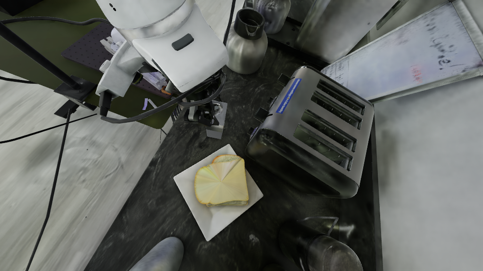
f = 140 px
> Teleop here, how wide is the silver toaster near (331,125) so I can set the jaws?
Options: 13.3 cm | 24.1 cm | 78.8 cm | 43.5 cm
24.1 cm
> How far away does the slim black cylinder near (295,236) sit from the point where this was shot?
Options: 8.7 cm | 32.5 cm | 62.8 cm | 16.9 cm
32.5 cm
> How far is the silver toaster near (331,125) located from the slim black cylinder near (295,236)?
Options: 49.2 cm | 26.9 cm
26.9 cm
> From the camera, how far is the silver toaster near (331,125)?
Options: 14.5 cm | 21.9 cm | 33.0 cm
33.0 cm
